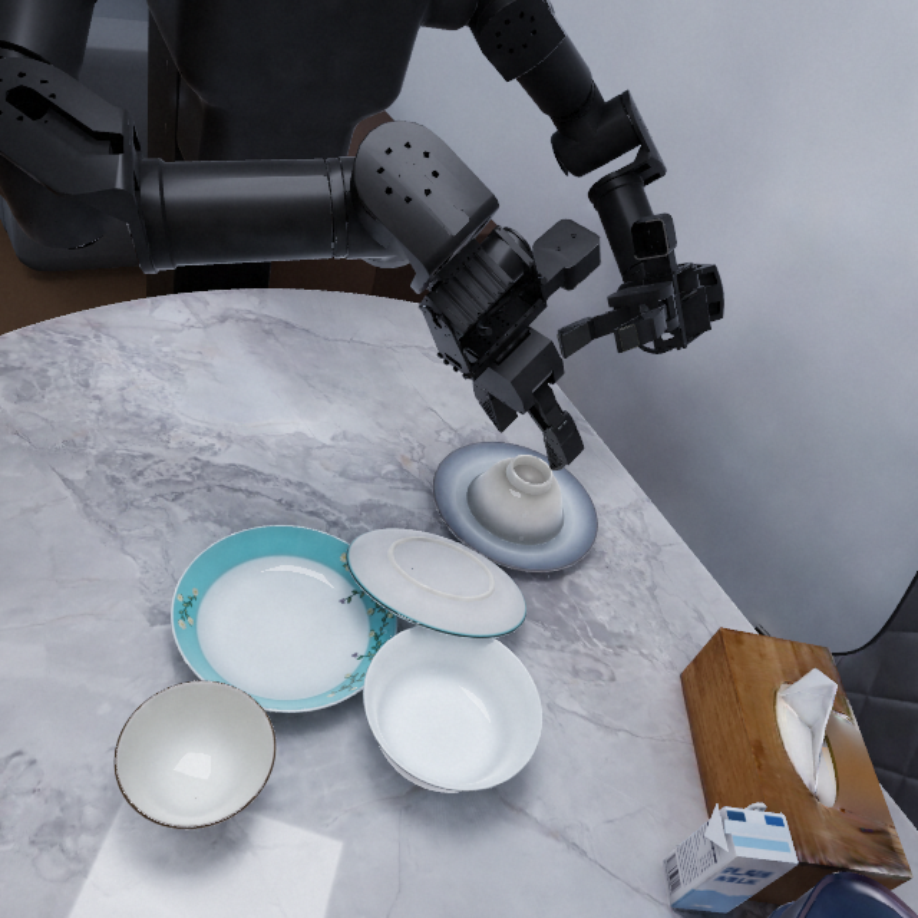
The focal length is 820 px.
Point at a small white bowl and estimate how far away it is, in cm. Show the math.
Position in the image: (494, 502)
Endpoints: (494, 463), (540, 543)
Apparent span = sqrt((540 - 494)^2 + (543 - 463)^2) = 92 px
Physical span ≈ 10.5 cm
Distance = focal length * physical span / apparent span = 820 * 10.5 / 92 = 93.6 cm
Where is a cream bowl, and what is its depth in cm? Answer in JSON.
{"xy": [171, 737], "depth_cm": 64.8}
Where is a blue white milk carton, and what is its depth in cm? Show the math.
Position in the image: (699, 867)
Endpoints: (702, 824), (751, 896)
Apparent span = sqrt((751 - 702)^2 + (896 - 824)^2) = 87 px
Physical span ≈ 7.2 cm
Distance = focal length * physical span / apparent span = 820 * 7.2 / 87 = 67.9 cm
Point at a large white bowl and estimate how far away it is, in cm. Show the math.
Position in the image: (435, 727)
Endpoints: (363, 697), (542, 728)
Apparent span = sqrt((542 - 363)^2 + (728 - 697)^2) = 182 px
Physical span ≈ 15.7 cm
Distance = focal length * physical span / apparent span = 820 * 15.7 / 182 = 70.7 cm
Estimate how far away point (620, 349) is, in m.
0.919
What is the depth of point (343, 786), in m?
0.683
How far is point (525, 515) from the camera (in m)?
0.910
